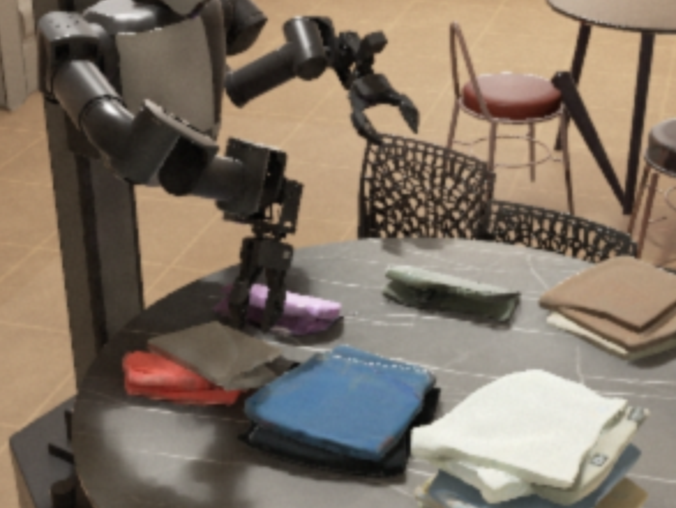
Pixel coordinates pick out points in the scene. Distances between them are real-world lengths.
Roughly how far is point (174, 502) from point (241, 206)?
52.5 centimetres

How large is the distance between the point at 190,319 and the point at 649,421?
0.901 metres

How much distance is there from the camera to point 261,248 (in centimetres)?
225.3

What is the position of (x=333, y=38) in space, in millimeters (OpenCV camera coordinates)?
(-10, -470, 2761)

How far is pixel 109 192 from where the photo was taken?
2.612 metres

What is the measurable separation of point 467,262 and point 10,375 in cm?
165.3

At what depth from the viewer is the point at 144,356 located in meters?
2.310

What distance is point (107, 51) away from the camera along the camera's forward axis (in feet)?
7.301

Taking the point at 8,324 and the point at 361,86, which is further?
the point at 8,324

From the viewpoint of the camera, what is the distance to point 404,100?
2.766 meters

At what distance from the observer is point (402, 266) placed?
261.0 centimetres

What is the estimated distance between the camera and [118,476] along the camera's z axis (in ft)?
6.687

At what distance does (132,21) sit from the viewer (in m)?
2.248

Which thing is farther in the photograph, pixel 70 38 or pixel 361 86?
pixel 361 86

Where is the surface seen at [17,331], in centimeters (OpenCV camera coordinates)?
(-100.3, 24.2, 398.0)

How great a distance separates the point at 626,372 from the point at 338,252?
724 mm

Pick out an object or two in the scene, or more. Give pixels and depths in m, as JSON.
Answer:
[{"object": "blue denim shorts", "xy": [338, 419], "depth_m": 2.086}, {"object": "coral shorts", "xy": [174, 386], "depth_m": 2.214}, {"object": "folded brown garment", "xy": [584, 299], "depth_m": 2.457}, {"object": "grey shorts", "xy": [222, 345], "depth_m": 2.269}, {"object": "folded white garment", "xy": [550, 423], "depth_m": 1.872}, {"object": "purple drawstring shorts", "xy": [298, 308], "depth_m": 2.402}]

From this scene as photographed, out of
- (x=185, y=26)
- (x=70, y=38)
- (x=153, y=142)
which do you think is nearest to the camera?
(x=153, y=142)
